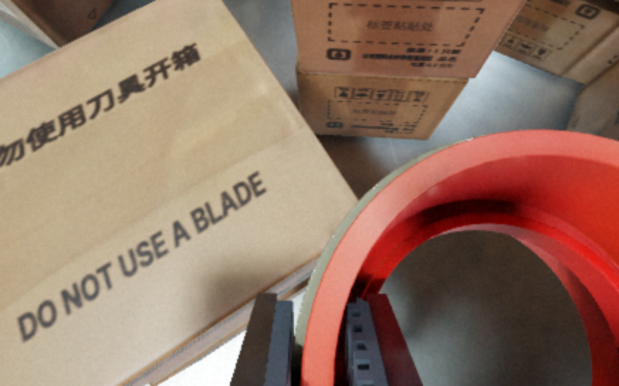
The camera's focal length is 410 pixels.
The vector from point <596, 315> to the small brown box located at <396, 100> has a length of 25 cm.
The small brown box located at <396, 100> is at a depth of 33 cm.
From the lens, point <533, 258> is about 39 cm away.
In camera coordinates, point <232, 273> has a depth of 15 cm.
Measured in 3D, the distance from point <288, 217> to point <232, 273> is 3 cm.
